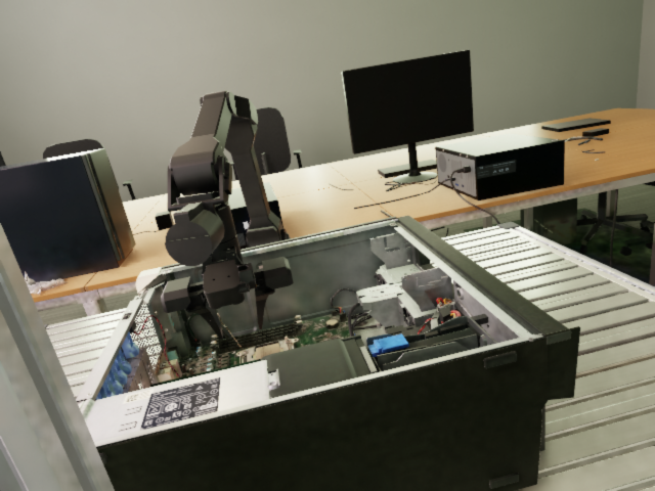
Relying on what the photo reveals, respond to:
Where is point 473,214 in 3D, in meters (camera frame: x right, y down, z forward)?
(0.488, -0.105, 1.494)

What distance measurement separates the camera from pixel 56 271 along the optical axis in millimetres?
1432

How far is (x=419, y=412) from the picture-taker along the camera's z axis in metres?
0.393

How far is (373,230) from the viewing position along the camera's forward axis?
772mm

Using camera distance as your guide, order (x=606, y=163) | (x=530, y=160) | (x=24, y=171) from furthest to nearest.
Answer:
(x=606, y=163), (x=530, y=160), (x=24, y=171)

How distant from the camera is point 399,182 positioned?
194.0 centimetres

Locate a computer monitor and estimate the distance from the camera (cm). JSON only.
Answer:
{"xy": [430, 96], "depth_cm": 184.9}

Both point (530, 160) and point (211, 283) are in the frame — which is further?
point (530, 160)

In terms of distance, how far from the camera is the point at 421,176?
1.950m

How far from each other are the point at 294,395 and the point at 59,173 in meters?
1.291

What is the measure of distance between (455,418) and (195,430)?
8.91 inches

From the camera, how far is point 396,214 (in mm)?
1526

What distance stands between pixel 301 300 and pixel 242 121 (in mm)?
336

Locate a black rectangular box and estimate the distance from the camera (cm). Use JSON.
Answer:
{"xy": [393, 344], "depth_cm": 42.7}

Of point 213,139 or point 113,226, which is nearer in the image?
point 213,139

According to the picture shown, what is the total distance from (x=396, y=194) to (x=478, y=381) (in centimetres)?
142.1

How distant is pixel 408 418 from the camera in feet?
1.291

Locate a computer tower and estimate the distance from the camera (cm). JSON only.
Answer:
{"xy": [514, 172], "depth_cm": 149.7}

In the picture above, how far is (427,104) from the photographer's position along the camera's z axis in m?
1.857

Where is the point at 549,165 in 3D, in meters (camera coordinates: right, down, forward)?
(0.746, -0.271, 1.502)
